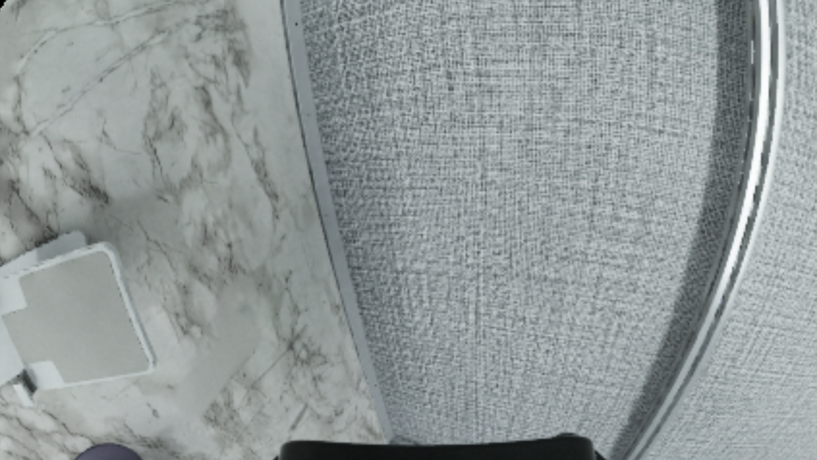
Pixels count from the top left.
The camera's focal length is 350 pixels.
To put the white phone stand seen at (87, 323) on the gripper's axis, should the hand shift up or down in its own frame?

up

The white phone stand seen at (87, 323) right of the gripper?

no

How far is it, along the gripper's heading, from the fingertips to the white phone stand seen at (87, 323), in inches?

roughly 0.9 in

